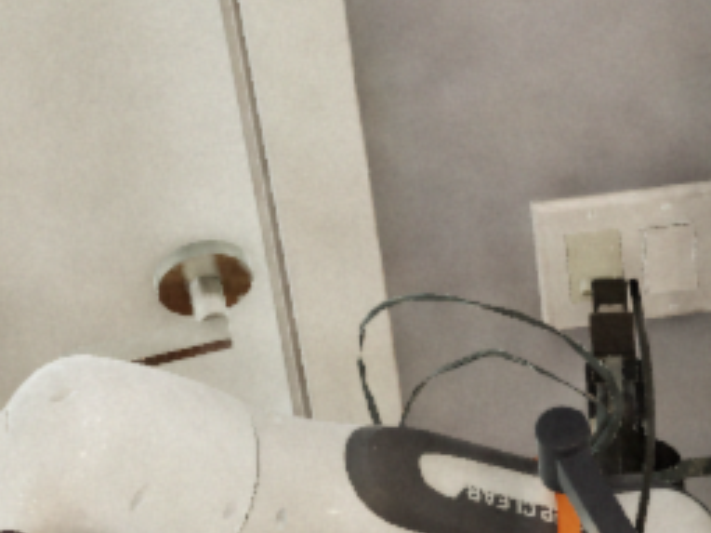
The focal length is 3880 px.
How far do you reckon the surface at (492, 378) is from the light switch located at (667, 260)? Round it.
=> 16 cm
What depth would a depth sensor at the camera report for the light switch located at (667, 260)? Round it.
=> 240 cm
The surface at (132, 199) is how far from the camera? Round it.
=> 262 cm
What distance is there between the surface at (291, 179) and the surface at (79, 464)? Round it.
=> 40 cm
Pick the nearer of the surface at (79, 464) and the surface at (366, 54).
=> the surface at (79, 464)
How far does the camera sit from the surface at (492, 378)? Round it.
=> 249 cm
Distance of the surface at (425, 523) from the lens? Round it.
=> 201 cm
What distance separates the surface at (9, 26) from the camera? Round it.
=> 247 cm
